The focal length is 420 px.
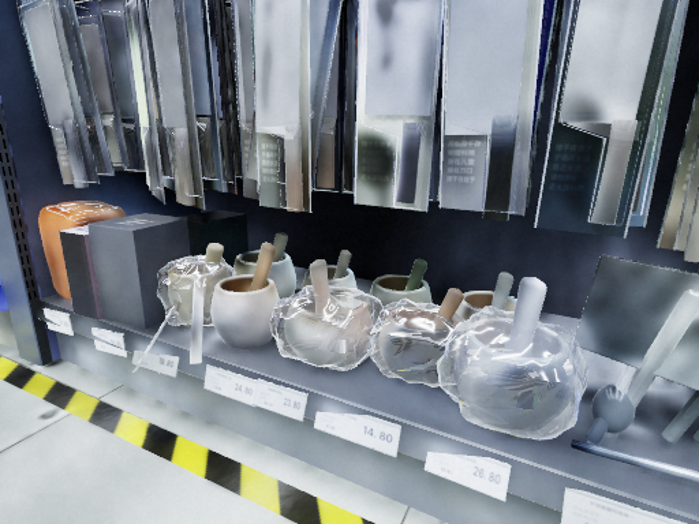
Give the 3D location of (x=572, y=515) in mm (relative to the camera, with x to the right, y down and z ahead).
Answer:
(230, 261, 430)

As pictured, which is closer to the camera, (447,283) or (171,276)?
(171,276)

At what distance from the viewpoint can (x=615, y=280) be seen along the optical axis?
0.493 m

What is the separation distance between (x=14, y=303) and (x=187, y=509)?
2.054 feet

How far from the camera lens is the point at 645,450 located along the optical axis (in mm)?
478

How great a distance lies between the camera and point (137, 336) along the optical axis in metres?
0.733

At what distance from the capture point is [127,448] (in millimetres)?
671

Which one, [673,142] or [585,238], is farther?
[585,238]

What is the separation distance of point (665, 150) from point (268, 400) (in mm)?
769

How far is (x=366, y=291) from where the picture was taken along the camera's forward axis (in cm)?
95.4

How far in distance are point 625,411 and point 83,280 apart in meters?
0.859

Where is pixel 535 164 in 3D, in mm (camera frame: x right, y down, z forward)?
(359, -188, 801)

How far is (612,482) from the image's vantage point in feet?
1.419

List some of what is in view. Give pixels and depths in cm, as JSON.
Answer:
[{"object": "cleaver packet", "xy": [55, 93], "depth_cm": 75.5}, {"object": "dark carton", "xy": [134, 289], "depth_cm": 72.6}]

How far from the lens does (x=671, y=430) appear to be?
47.9 cm

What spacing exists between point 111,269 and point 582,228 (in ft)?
2.418

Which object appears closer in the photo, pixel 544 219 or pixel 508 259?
pixel 544 219

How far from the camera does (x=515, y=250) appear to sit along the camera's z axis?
2.814 ft
